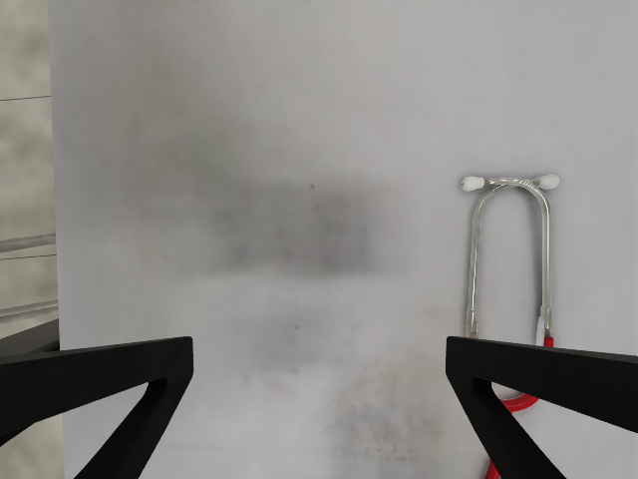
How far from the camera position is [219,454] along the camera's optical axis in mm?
206

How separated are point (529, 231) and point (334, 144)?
17.3 centimetres

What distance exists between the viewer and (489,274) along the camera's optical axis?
197 mm

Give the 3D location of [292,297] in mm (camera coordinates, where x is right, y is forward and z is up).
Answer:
(-22, 198, -48)

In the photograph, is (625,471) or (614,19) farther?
(625,471)

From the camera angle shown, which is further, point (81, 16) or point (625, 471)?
point (625, 471)

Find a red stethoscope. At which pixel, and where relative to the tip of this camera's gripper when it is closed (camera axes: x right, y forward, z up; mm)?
[546, 221], offset (172, 95, 55)

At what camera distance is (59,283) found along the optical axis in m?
0.198

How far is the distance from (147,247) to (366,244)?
0.588 ft

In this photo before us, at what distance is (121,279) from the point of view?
0.197 metres

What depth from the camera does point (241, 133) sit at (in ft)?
0.625

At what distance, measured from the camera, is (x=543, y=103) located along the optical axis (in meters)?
0.189

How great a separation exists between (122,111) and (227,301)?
0.173 metres

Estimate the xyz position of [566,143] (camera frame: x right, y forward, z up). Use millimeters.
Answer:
(197, 191, 77)

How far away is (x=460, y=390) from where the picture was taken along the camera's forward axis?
76 mm

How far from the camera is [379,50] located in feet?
0.612

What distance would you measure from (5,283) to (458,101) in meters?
1.576
